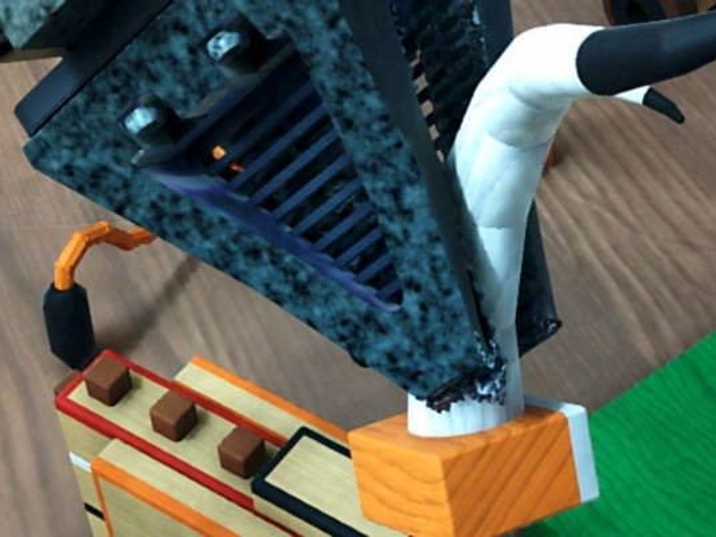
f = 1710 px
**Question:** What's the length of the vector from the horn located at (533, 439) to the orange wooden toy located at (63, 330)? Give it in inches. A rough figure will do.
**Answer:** 19

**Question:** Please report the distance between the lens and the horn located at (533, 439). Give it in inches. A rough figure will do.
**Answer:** 11

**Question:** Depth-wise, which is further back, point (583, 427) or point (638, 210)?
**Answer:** point (638, 210)

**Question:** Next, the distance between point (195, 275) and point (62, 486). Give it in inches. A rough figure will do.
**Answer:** 5

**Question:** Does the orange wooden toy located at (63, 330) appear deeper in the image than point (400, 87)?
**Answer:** yep

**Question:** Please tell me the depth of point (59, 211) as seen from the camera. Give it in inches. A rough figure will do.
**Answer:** 34

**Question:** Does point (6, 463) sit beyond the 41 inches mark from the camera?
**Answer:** nope

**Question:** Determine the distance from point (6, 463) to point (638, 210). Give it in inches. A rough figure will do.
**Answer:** 13

